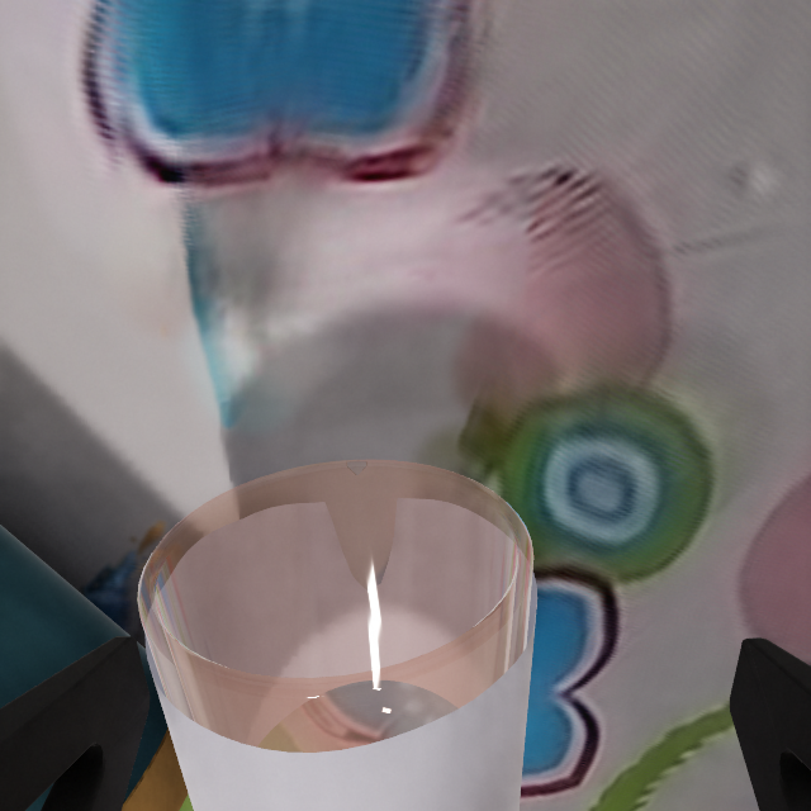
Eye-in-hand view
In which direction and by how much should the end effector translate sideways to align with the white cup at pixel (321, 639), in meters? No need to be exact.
left by 0.03 meters

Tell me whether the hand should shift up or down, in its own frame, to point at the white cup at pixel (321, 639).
down

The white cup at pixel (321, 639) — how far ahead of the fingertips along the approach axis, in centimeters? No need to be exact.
5 centimeters

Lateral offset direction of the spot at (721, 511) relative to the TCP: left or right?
right

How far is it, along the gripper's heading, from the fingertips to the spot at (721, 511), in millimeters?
59 millimeters

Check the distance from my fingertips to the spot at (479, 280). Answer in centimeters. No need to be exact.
8 centimeters

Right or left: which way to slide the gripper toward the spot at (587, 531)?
right

